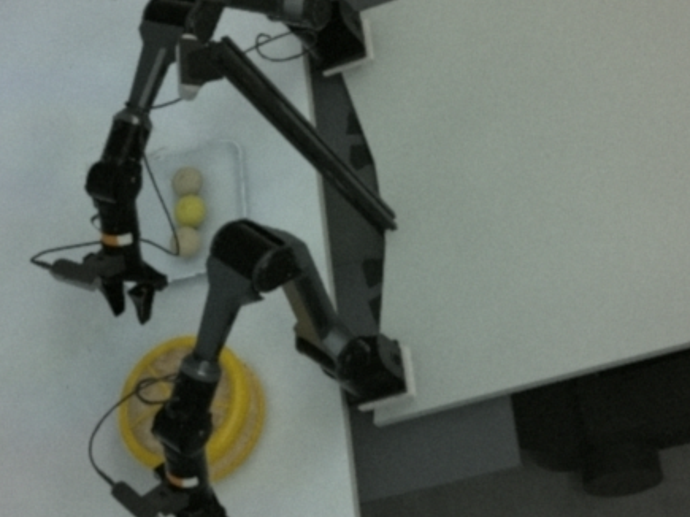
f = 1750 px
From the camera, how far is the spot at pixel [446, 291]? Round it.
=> 2.6 metres.
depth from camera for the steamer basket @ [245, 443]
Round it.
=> 2.6 metres.
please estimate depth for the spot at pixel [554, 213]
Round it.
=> 2.6 metres.
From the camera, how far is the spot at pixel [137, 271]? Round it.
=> 2.5 metres.
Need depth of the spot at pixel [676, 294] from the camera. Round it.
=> 2.5 metres.
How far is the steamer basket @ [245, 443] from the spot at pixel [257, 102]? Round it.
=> 0.6 metres.
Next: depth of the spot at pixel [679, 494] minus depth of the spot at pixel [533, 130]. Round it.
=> 0.4 metres.
